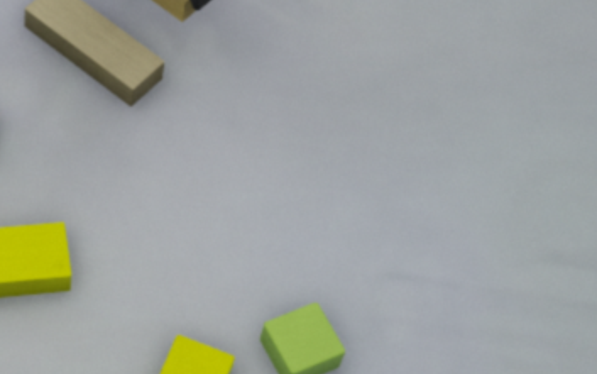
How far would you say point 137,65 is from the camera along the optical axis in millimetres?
769

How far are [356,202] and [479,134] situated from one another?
0.260ft

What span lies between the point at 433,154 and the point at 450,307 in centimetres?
8.6

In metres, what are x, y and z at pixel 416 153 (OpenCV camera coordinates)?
(0.059, -0.017, 0.784)

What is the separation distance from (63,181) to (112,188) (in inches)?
0.93

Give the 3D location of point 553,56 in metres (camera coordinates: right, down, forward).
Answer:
(0.134, -0.069, 0.832)

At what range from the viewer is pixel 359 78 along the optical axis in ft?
2.64

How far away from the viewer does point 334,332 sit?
0.70 metres

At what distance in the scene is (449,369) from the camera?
72.2cm

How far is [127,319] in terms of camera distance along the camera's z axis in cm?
71.0

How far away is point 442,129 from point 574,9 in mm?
116

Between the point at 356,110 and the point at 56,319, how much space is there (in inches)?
7.56

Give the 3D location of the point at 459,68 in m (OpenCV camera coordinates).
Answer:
(0.083, -0.062, 0.818)

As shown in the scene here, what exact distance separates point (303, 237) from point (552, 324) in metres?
0.12

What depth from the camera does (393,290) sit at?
2.427ft

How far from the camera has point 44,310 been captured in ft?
2.31

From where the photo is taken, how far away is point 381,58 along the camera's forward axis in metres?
0.81

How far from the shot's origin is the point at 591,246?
0.77 metres
